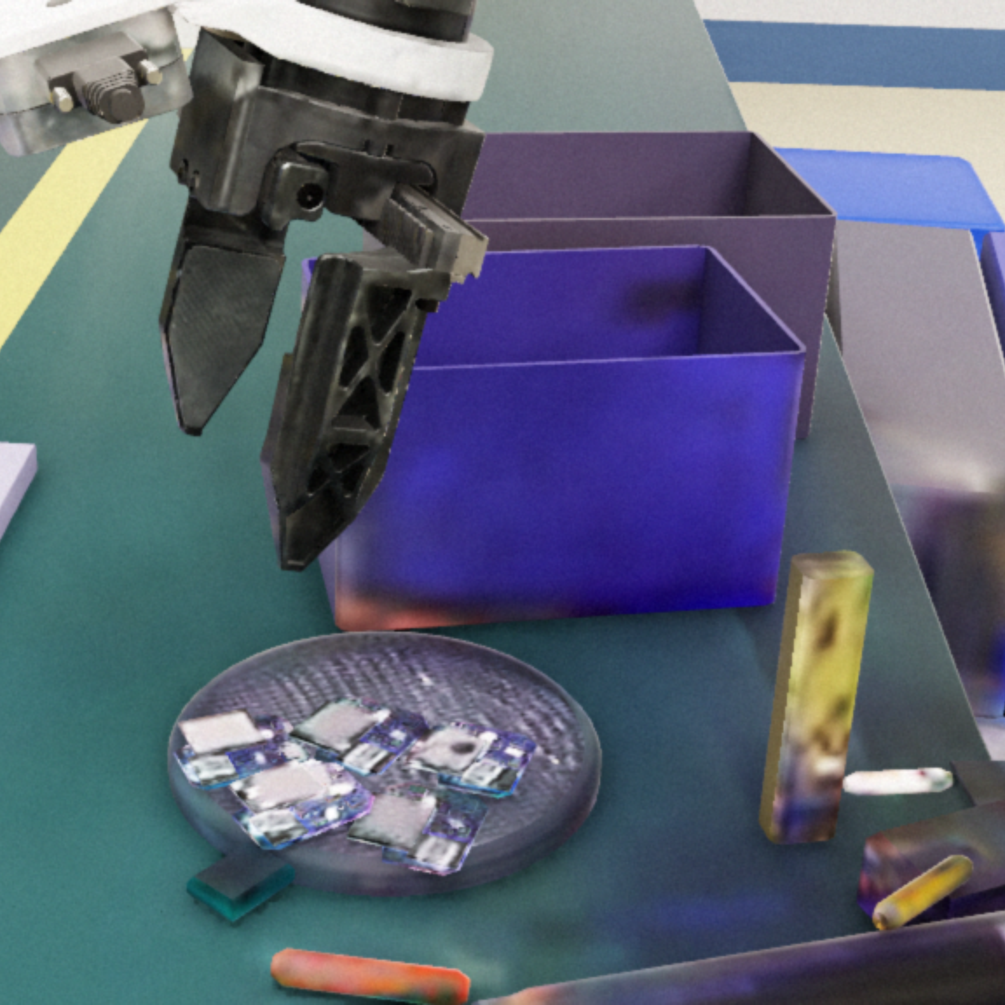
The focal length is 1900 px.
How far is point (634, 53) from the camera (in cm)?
134.5
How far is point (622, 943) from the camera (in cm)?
47.8
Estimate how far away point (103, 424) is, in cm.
75.2
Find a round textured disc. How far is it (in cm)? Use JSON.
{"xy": [334, 663], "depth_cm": 57.5}
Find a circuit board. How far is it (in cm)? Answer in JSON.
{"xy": [260, 747], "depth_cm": 53.3}
